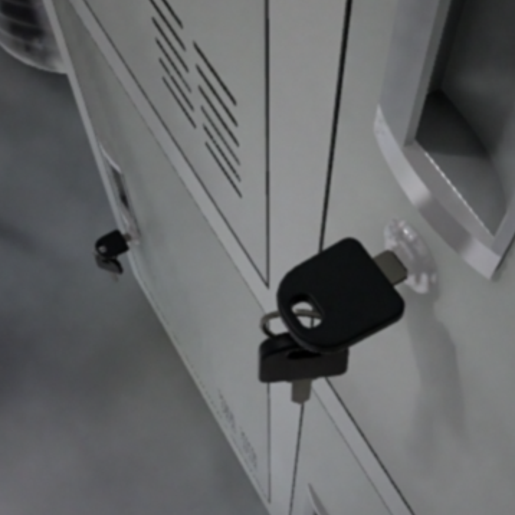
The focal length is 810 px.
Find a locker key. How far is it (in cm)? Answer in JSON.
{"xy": [344, 304], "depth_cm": 17.7}
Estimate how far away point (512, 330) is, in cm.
16.1
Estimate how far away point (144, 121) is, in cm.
41.0
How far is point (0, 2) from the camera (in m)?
0.896
